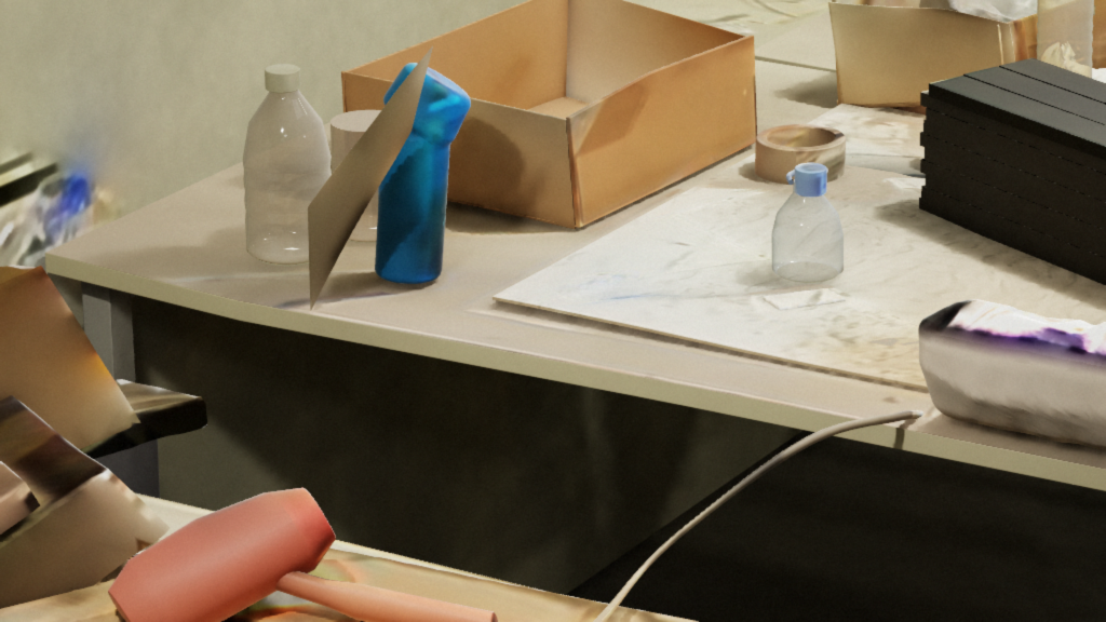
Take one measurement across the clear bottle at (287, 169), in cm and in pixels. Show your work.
Real size: about 21.9 cm
Edge pixels: (287, 63), (287, 266)
Size in the image = 266 - 63 = 203 px
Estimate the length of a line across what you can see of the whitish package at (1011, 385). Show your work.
Real size: about 11.8 cm
Edge pixels: (1004, 429), (1025, 312)
Size in the image = sqrt((1025 - 1004)^2 + (429 - 312)^2) = 119 px
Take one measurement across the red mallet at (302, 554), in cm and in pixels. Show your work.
Real size: about 9.9 cm
Edge pixels: (302, 488), (302, 599)
Size in the image = 599 - 488 = 111 px
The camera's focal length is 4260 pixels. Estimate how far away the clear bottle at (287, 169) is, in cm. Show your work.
Distance from the camera = focal length * real size / size in the image = 4260 * 21.9 / 203 = 459.6 cm
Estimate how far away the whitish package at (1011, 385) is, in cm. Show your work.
Distance from the camera = focal length * real size / size in the image = 4260 * 11.8 / 119 = 422.4 cm
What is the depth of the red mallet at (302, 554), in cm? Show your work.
Distance from the camera = focal length * real size / size in the image = 4260 * 9.9 / 111 = 379.9 cm
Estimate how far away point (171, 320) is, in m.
4.905
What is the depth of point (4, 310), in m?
3.938
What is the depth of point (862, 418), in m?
4.166
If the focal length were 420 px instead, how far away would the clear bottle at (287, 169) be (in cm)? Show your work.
Distance from the camera = focal length * real size / size in the image = 420 * 21.9 / 203 = 45.3 cm
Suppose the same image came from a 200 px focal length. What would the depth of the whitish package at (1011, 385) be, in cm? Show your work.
Distance from the camera = focal length * real size / size in the image = 200 * 11.8 / 119 = 19.8 cm
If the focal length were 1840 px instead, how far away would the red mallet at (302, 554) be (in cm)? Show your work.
Distance from the camera = focal length * real size / size in the image = 1840 * 9.9 / 111 = 164.1 cm
